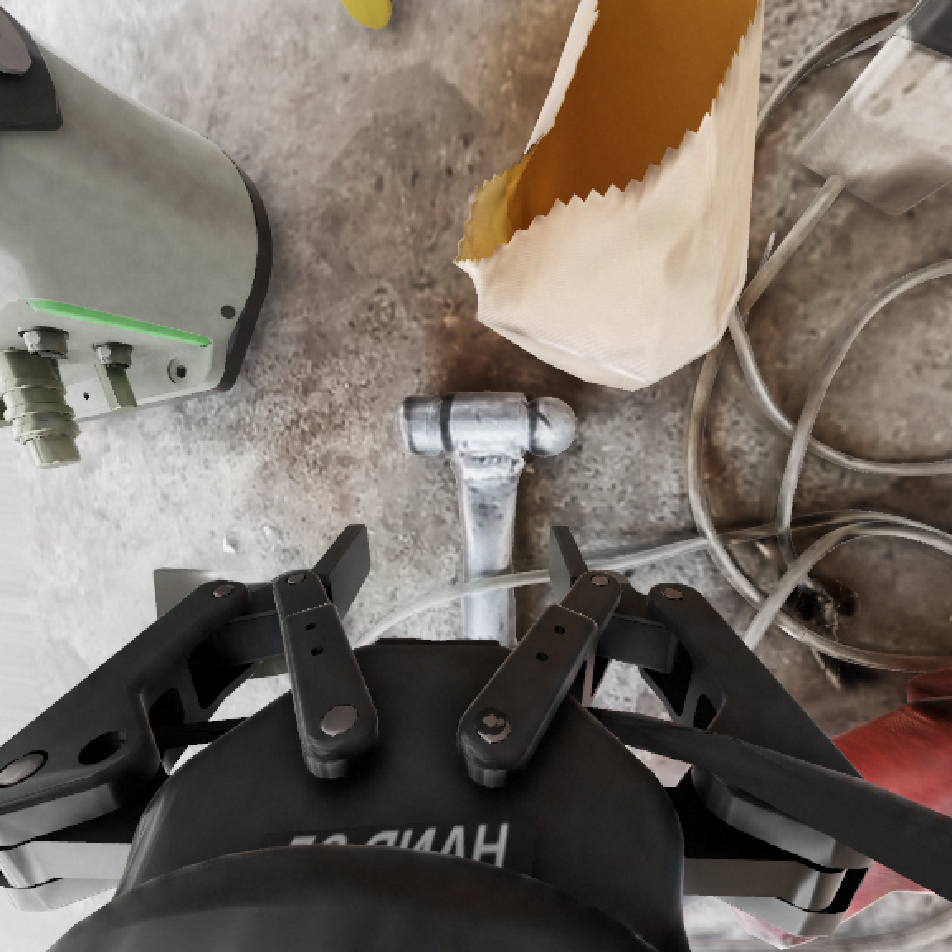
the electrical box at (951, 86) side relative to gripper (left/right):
right
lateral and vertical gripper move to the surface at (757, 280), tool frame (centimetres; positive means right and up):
(+15, +11)
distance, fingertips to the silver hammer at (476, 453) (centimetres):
5
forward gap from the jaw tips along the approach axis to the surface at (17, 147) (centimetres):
2
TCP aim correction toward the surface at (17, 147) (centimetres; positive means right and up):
(-16, +15)
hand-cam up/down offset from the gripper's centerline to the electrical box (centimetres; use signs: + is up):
+17
